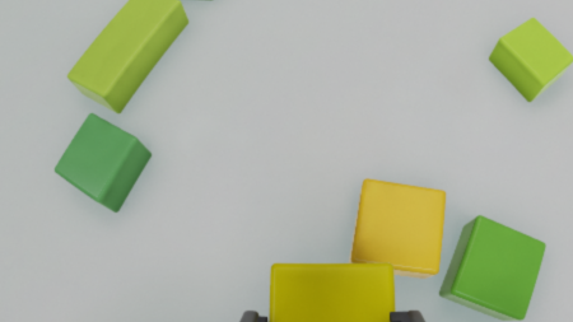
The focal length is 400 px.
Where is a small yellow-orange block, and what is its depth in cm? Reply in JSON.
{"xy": [391, 237], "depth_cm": 12.3}
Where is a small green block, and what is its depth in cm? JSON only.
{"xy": [113, 172], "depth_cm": 13.1}
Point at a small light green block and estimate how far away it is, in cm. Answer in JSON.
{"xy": [536, 70], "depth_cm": 15.0}
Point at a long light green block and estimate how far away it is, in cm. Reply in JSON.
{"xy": [112, 69], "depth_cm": 15.1}
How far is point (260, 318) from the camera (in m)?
0.082
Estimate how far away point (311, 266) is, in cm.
8.8
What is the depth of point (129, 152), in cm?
13.5
